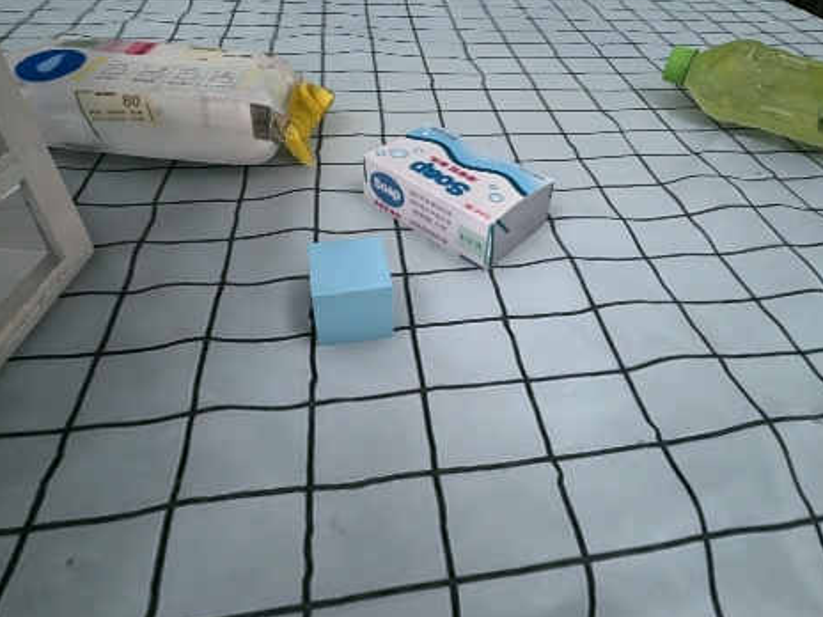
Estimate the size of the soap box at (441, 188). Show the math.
Physical size ≈ 11.1 cm
Edges: (365, 153), (533, 232)
Apparent size = sqrt((533 - 365)^2 + (232 - 153)^2) = 186 px
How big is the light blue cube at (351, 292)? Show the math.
Physical size ≈ 4.9 cm
Edges: (346, 239), (357, 342)
Apparent size = sqrt((357 - 346)^2 + (342 - 239)^2) = 104 px
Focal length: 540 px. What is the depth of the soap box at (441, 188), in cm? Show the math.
Depth = focal length * physical size / apparent size = 540 * 11.1 / 186 = 32.2 cm
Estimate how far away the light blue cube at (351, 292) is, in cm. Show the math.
Depth = focal length * physical size / apparent size = 540 * 4.9 / 104 = 25.4 cm
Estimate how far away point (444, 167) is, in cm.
31.6
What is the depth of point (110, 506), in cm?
19.4
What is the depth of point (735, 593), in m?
0.195
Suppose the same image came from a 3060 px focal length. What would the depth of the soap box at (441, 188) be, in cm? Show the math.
Depth = focal length * physical size / apparent size = 3060 * 11.1 / 186 = 182.6 cm
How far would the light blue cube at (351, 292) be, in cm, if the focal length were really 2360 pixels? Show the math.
Depth = focal length * physical size / apparent size = 2360 * 4.9 / 104 = 111.2 cm
